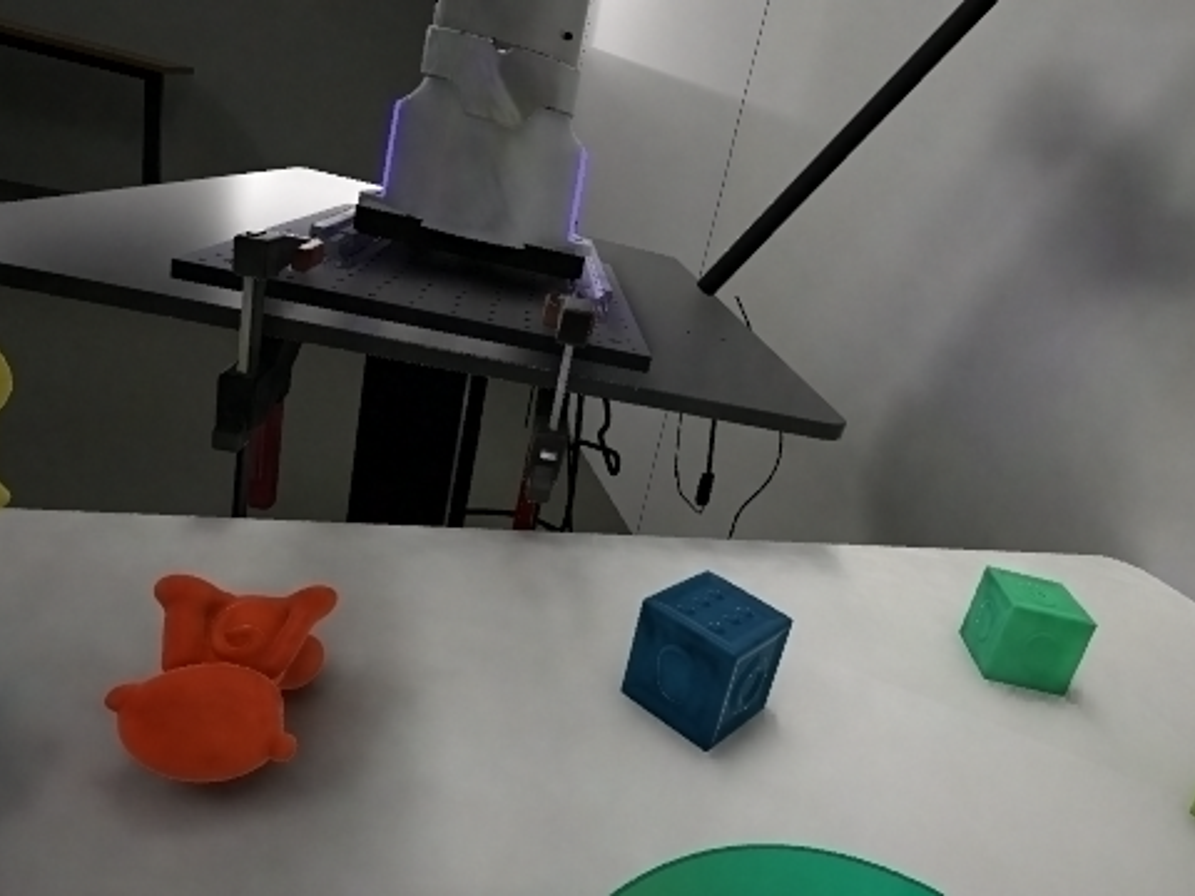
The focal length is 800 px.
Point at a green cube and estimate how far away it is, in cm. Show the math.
Location: (1029, 653)
Endpoints: (966, 616), (1087, 647)
Apparent size = sqrt((1087 - 966)**2 + (647 - 616)**2) = 125 px
Real size ~ 7.5 cm
Distance = focal length * real size / apparent size = 800 * 7.5 / 125 = 48.0 cm
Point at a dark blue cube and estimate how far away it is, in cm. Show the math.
Location: (683, 673)
Endpoints: (663, 721), (742, 590)
Apparent size = sqrt((742 - 663)**2 + (721 - 590)**2) = 153 px
Real size ~ 7.4 cm
Distance = focal length * real size / apparent size = 800 * 7.4 / 153 = 38.7 cm
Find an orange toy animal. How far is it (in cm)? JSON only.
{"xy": [207, 700], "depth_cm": 27.7}
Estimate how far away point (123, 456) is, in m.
1.730
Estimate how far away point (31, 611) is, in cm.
34.5
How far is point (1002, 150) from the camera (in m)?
0.994
